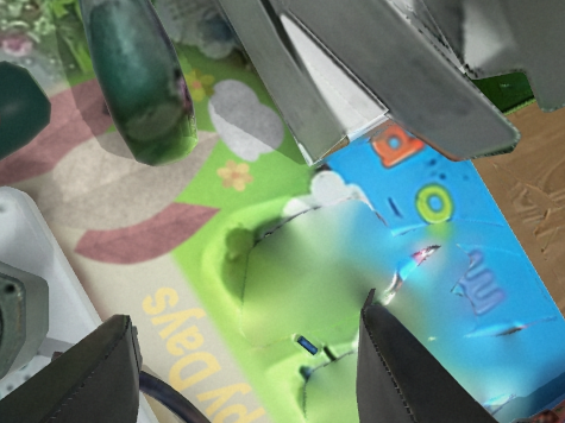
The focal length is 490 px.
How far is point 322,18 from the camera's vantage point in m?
0.144

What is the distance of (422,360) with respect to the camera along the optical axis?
0.205 feet

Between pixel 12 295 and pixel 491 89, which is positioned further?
pixel 491 89

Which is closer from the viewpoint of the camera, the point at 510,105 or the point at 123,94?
the point at 123,94

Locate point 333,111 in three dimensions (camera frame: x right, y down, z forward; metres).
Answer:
(0.016, -0.031, 0.153)

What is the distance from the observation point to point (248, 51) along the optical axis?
0.647 feet

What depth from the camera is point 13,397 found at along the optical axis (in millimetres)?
57

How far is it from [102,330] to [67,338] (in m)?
0.102

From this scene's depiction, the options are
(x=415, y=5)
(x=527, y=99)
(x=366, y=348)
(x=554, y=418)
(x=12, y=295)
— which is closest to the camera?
(x=366, y=348)

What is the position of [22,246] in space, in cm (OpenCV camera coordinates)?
(-8.7, 1.2, 16.5)

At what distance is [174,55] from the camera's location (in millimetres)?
175

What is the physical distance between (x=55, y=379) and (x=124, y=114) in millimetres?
119

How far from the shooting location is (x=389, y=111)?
15.6cm

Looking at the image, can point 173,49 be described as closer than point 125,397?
No

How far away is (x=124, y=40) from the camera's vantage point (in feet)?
0.538

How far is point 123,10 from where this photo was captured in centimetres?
16.7

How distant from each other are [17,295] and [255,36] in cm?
11.7

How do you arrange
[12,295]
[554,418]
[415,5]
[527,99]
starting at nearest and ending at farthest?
[12,295]
[415,5]
[554,418]
[527,99]

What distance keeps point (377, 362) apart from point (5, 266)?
0.135m

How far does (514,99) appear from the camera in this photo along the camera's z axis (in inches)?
9.44

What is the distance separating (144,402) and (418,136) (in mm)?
131

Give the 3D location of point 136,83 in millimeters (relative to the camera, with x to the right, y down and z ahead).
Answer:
(-48, -42, 163)

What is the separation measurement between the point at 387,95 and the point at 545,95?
4.5 centimetres
